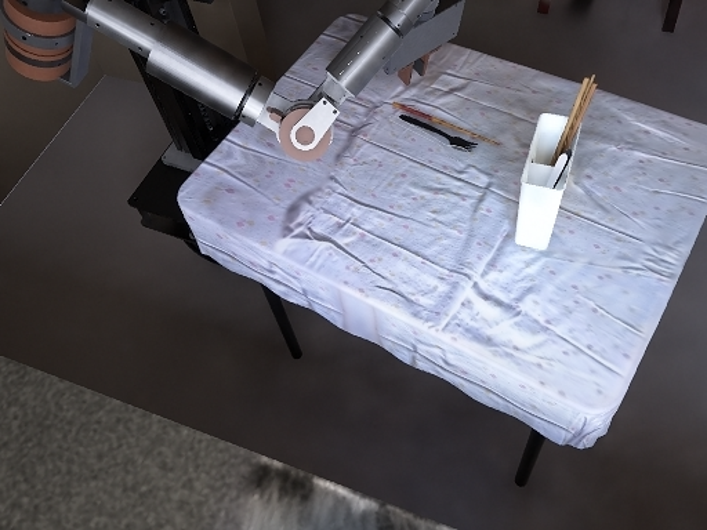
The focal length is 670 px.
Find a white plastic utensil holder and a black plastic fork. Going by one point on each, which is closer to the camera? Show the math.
White plastic utensil holder: at (533, 233), depth ≈ 109.0 cm
Black plastic fork: at (464, 142), depth ≈ 126.2 cm
Depths: 109.0 < 126.2
Closer to the camera: white plastic utensil holder
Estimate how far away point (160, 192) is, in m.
1.754
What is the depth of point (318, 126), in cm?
82.2
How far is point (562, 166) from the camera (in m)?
1.031
